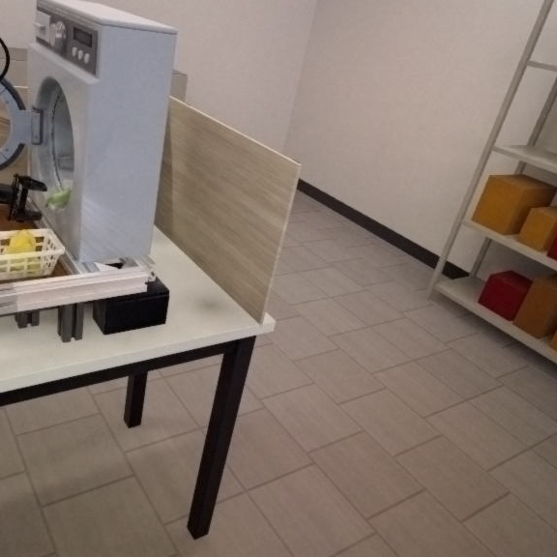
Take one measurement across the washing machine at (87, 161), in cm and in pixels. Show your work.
Real size ≈ 47.1 cm
Opposite edges: (75, 259), (107, 5)
Size in pixels = √((107 − 75)² + (259 − 5)²) = 256 px
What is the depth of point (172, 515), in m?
1.635
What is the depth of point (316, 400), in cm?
223.0
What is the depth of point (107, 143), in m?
0.960
